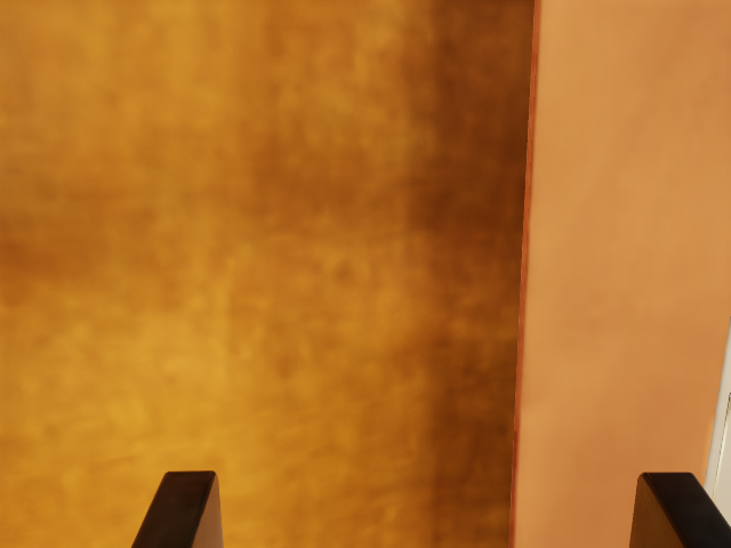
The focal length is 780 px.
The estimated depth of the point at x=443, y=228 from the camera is 189 mm.
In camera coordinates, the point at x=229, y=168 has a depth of 164 mm.
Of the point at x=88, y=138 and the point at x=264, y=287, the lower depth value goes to the point at x=88, y=138.
